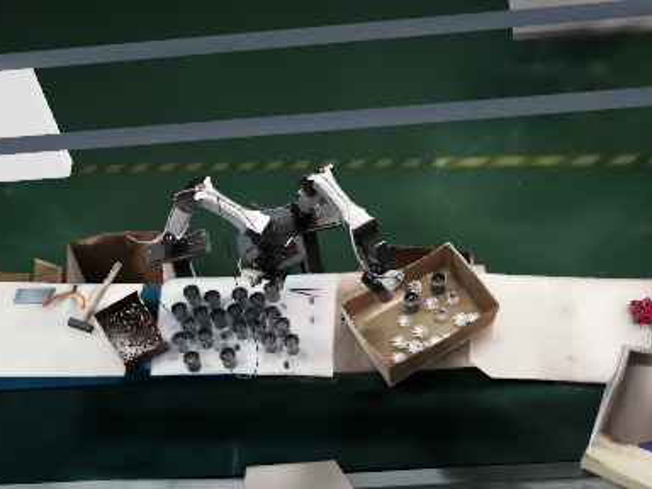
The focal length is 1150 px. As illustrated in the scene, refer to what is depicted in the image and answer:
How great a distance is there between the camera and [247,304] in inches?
150.07

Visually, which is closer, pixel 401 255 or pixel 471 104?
pixel 471 104

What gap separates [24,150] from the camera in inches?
104.72

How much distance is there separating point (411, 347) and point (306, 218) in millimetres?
606

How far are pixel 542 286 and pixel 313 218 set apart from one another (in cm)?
80.7

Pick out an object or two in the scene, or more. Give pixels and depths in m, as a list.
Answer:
- white board [586, 343]: 3.607 m

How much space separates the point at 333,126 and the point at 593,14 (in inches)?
26.74

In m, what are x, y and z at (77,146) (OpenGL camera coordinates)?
(-0.579, 0.227, -2.652)

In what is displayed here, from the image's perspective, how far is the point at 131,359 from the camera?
365.8 centimetres

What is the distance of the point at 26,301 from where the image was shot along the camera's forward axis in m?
3.91

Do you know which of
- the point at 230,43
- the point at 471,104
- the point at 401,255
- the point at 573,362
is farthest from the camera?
the point at 401,255

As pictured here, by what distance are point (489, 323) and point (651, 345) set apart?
19.50 inches

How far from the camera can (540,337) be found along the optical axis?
363.8 centimetres

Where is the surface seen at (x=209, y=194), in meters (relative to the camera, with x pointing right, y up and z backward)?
(-0.364, 0.157, -3.573)

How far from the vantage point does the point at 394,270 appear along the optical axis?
346.9cm

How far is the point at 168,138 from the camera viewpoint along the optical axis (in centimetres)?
263.1

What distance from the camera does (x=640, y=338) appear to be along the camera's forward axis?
11.808 ft

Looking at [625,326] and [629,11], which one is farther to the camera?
[625,326]
